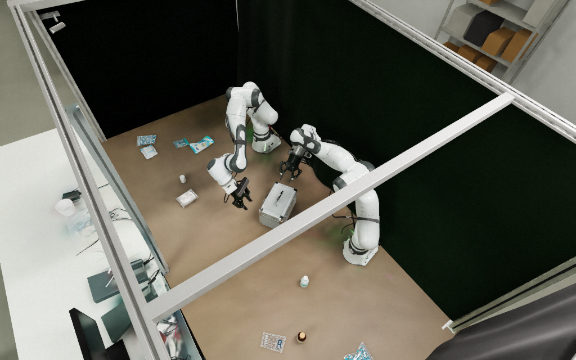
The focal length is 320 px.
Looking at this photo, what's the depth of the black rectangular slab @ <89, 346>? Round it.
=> 1.4m
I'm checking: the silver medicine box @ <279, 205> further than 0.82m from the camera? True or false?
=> true
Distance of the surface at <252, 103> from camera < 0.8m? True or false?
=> false
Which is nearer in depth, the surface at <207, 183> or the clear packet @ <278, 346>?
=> the clear packet @ <278, 346>
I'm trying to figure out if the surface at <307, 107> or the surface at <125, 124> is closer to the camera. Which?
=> the surface at <307, 107>
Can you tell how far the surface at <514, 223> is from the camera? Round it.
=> 1.2m
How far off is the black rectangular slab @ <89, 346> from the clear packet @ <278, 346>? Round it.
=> 0.8m
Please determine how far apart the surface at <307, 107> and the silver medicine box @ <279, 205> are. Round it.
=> 0.7m
